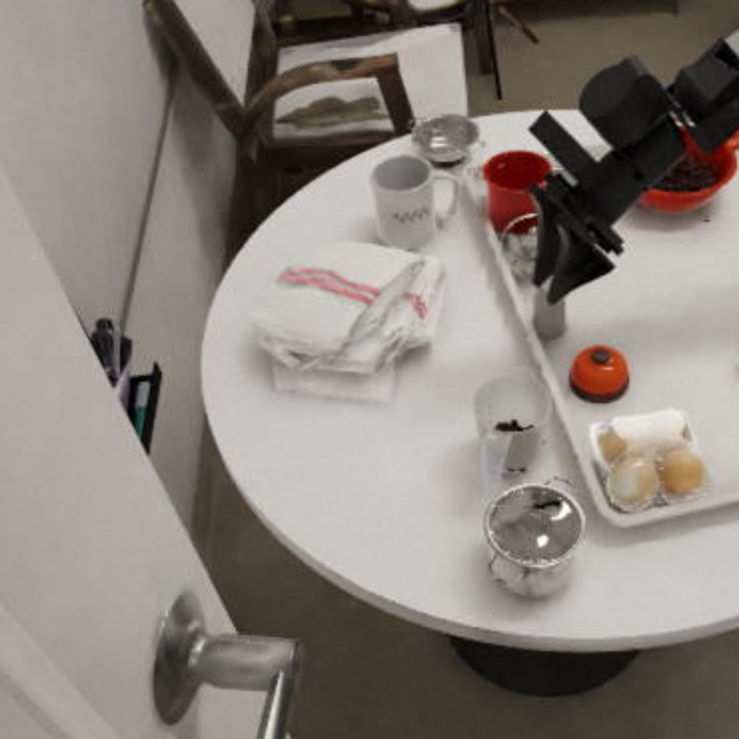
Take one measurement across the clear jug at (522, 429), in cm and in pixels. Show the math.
True size ≈ 7.1 cm
Edge pixels: (479, 435), (546, 427)
Apparent size = √((546 - 479)² + (435 - 427)²) = 67 px
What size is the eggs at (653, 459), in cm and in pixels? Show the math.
True size ≈ 10.3 cm
Edge pixels: (599, 469), (700, 452)
Apparent size = √((700 - 599)² + (469 - 452)²) = 102 px
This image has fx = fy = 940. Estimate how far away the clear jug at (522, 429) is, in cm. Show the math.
Depth = focal length · true size / apparent size = 940 · 7.1 / 67 = 99.6 cm
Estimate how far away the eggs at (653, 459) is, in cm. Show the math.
Depth = focal length · true size / apparent size = 940 · 10.3 / 102 = 94.9 cm
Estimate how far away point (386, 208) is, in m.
1.223
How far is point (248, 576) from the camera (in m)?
1.815
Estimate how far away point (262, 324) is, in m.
1.117
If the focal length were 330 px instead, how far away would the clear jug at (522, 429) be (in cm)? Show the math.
Depth = focal length · true size / apparent size = 330 · 7.1 / 67 = 35.0 cm
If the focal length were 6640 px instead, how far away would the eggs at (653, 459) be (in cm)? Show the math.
Depth = focal length · true size / apparent size = 6640 · 10.3 / 102 = 670.5 cm
